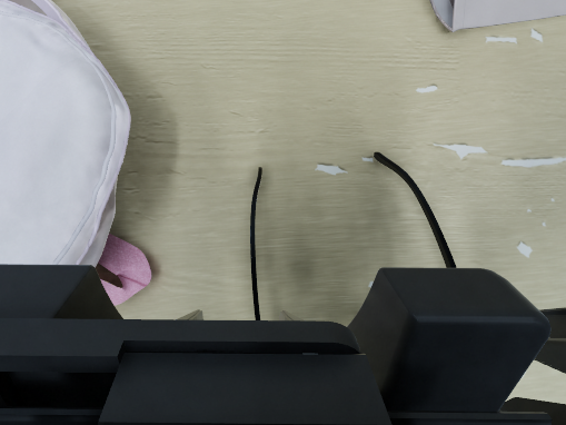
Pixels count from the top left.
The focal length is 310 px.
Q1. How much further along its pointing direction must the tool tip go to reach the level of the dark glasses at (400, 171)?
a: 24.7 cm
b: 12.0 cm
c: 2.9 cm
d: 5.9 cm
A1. b

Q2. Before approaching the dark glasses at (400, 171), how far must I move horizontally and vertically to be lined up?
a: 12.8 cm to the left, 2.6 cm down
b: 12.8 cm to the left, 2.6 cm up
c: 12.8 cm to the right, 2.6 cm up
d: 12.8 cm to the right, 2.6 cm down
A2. c

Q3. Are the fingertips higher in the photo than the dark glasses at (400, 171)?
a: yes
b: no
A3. b

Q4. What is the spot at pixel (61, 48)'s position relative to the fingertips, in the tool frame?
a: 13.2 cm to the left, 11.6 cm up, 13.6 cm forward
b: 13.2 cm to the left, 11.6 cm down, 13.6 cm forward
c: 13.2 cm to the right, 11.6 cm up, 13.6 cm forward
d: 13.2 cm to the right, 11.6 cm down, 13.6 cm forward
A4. a

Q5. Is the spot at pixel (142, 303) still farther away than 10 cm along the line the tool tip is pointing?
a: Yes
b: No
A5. b

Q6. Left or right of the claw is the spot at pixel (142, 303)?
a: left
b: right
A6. a

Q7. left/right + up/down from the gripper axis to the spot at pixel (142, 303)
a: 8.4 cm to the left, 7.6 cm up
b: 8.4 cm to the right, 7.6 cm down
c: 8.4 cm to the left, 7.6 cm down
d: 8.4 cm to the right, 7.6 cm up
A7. c

